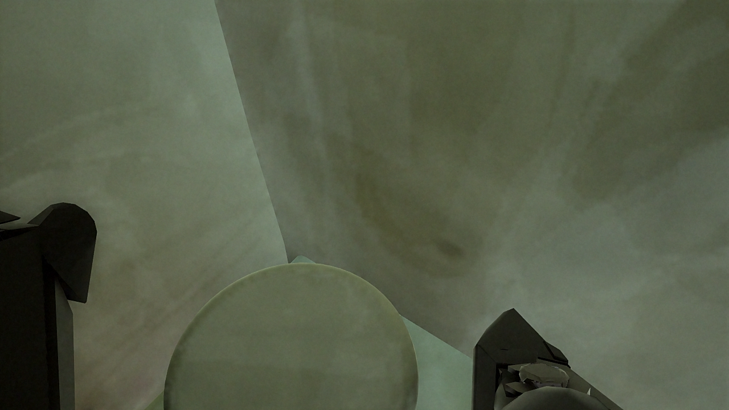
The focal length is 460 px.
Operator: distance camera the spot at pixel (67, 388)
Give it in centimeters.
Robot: 8.9 cm
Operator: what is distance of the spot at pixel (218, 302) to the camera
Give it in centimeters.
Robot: 10.1 cm
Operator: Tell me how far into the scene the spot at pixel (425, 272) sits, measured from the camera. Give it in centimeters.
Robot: 14.9 cm
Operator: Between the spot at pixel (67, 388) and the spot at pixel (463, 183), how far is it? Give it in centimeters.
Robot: 9.3 cm
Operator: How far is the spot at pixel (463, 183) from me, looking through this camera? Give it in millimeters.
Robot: 112 mm
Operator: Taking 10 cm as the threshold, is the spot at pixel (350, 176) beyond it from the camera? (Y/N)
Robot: Y
